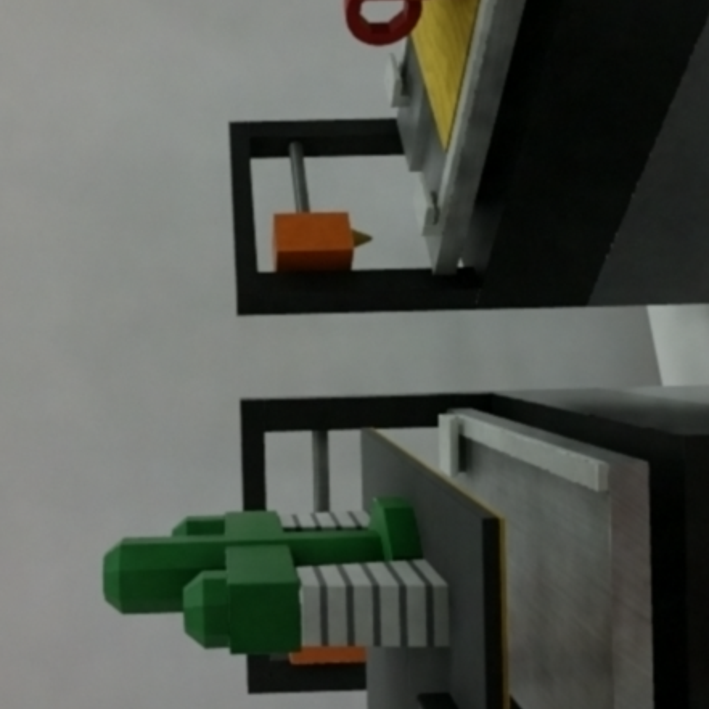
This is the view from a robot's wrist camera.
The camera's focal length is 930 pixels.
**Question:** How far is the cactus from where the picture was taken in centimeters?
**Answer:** 18.0

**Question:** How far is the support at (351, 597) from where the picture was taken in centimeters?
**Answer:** 17.9

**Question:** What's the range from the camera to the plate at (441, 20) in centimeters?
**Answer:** 36.4

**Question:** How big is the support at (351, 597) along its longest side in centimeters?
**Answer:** 2.8

